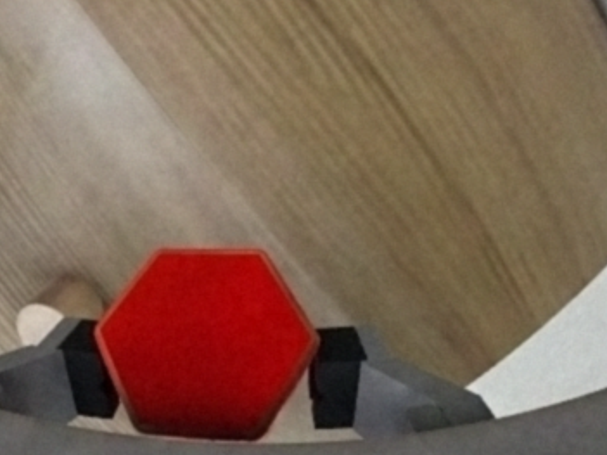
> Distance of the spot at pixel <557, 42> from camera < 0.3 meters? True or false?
True.
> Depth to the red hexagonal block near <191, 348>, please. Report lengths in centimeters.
7.5 centimeters.
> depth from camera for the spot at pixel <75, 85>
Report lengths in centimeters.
14.4 centimeters.
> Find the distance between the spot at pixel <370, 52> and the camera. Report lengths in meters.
0.148 meters.
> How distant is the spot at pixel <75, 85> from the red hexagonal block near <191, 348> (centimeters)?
12.3 centimeters.
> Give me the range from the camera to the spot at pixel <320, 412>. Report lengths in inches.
3.3 inches.
